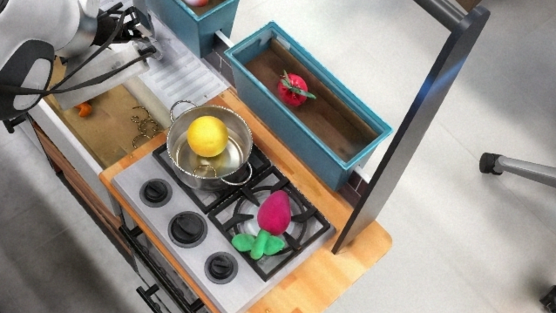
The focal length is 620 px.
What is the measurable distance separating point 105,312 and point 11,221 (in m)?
0.338

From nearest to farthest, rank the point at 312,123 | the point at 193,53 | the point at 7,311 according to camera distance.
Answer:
the point at 312,123
the point at 193,53
the point at 7,311

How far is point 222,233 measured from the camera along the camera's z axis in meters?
0.944

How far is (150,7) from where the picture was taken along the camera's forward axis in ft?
3.577

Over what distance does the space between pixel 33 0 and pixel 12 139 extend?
41.42 inches

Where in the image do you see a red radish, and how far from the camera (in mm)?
[298,90], 859 mm

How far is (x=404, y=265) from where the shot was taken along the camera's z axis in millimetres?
1584

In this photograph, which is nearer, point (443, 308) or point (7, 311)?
point (7, 311)

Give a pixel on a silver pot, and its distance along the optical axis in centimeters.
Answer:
(230, 173), 90.7 centimeters

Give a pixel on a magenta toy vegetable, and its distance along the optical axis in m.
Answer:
(274,212), 0.908 m

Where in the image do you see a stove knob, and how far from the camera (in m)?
[155, 195], 0.950 m

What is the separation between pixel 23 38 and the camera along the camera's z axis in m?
0.705

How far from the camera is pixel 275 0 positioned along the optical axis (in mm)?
1972

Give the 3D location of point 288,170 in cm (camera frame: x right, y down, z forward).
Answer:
(1.7, 2.3, 102.9)

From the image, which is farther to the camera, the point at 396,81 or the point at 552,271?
the point at 396,81

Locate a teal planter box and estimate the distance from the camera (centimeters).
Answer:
(352, 128), 92.6 centimeters

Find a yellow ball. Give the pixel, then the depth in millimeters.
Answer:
(209, 134), 938 millimeters

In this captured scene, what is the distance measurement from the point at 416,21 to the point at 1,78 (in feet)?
5.059

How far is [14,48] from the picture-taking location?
701 millimetres

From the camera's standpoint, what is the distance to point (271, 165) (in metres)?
1.014

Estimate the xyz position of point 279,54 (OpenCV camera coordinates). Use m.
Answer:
(0.002, -0.162, 0.975)

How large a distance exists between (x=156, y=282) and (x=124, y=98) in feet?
1.305

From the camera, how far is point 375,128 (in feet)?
2.958
